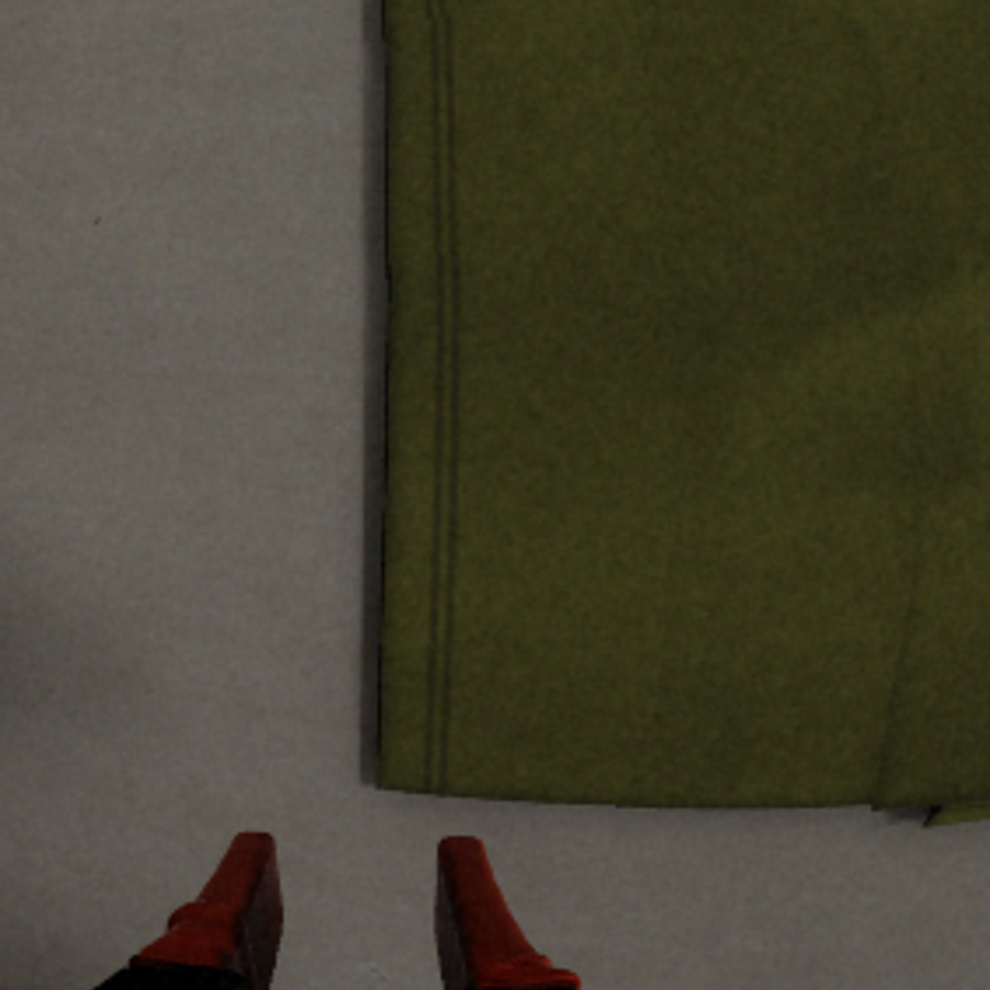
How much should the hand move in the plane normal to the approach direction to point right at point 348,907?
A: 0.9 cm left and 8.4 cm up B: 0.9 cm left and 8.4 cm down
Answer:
B
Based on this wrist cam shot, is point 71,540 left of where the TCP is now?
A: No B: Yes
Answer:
B
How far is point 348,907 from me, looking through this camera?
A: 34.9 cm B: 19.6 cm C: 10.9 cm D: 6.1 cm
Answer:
B
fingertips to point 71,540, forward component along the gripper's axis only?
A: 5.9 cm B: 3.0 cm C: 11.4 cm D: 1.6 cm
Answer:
C
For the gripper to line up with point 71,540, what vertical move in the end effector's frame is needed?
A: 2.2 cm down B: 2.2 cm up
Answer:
B
